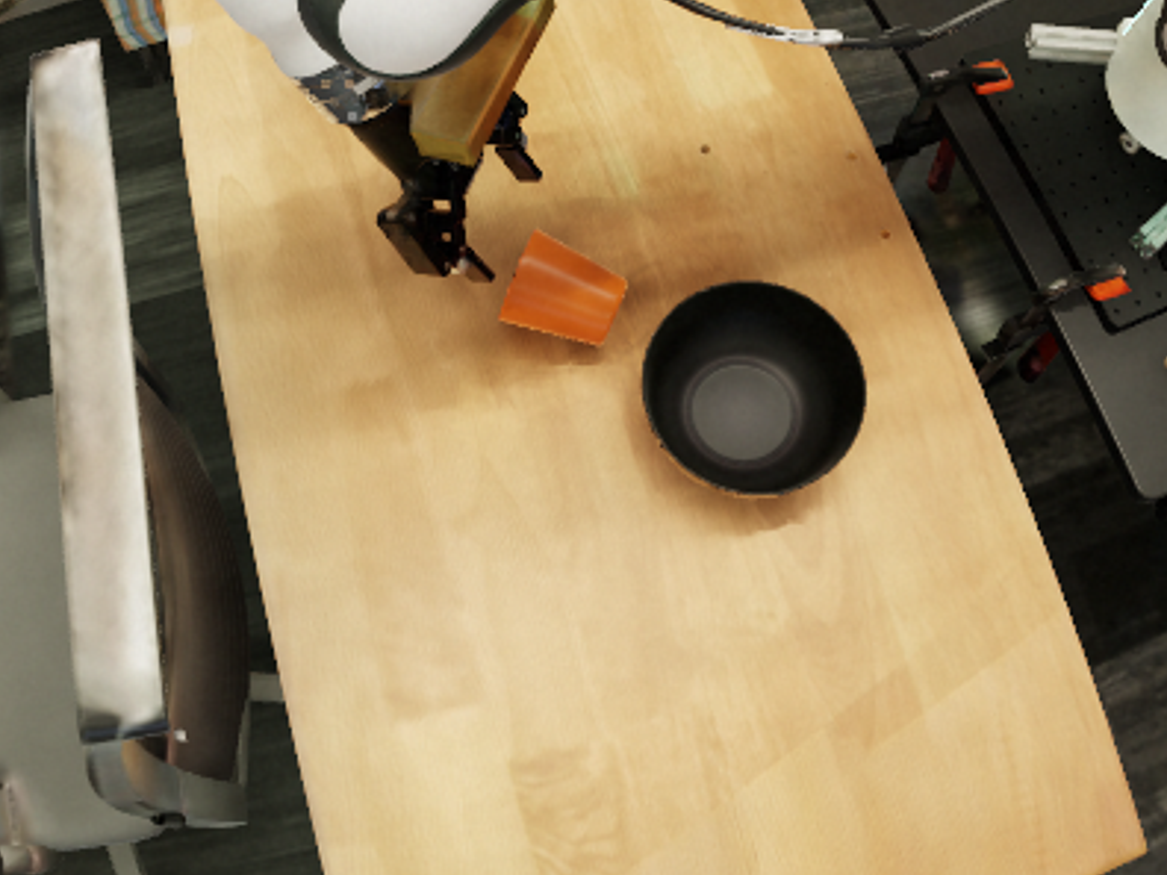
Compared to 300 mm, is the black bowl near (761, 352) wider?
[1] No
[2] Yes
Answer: 1
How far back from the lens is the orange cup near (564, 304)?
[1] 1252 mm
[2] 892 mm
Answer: 2
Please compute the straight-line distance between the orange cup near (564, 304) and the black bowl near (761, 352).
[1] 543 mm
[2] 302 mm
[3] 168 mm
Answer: 3
